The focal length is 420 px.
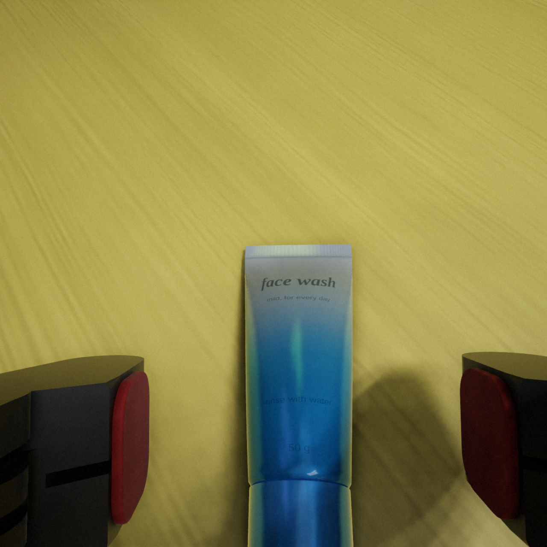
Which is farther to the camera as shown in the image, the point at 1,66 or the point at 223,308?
the point at 1,66

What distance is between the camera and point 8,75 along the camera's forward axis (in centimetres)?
27.7

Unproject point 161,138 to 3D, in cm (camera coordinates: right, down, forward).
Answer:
(-6.6, -7.9, 24.5)

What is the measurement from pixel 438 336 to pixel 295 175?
0.366 feet

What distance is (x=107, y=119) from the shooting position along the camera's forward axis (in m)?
0.254

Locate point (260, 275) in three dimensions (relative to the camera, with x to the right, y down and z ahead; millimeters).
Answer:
(-6, 1, 185)

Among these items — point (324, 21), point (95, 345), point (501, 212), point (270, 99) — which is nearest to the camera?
point (95, 345)

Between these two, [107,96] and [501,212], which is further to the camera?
[107,96]

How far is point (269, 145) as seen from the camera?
241 millimetres

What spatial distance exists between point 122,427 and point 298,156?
7.08 inches

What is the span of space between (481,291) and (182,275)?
13.9 centimetres

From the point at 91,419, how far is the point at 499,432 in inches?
3.76

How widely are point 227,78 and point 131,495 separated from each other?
0.250m

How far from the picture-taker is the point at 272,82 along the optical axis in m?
0.272

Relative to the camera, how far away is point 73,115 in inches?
10.08

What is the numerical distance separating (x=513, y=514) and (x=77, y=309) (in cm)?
17.5

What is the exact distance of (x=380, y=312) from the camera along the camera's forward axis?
0.609ft

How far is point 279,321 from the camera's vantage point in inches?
6.36

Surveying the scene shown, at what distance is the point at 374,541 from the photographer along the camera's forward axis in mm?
141

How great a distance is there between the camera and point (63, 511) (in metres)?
0.088

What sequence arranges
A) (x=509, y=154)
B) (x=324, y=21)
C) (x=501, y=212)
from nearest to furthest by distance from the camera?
(x=501, y=212)
(x=509, y=154)
(x=324, y=21)

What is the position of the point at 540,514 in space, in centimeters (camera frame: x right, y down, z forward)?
(5.9, 5.4, 9.2)

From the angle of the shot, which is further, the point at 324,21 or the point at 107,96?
the point at 324,21
